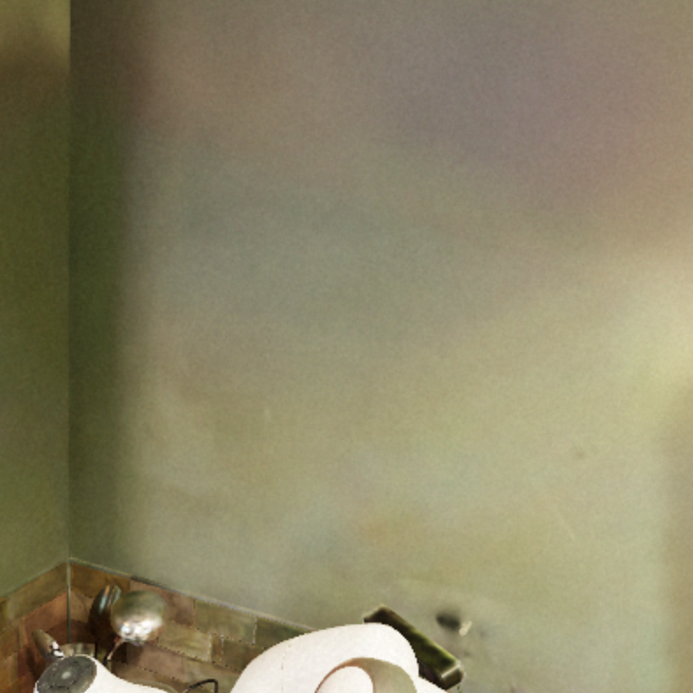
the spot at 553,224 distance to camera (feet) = 4.2
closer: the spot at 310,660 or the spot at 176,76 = spot at 310,660
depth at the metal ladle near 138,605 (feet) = 5.0
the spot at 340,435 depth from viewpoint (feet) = 4.7
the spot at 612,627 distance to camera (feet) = 4.3
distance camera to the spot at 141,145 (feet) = 4.8
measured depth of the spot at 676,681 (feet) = 4.3
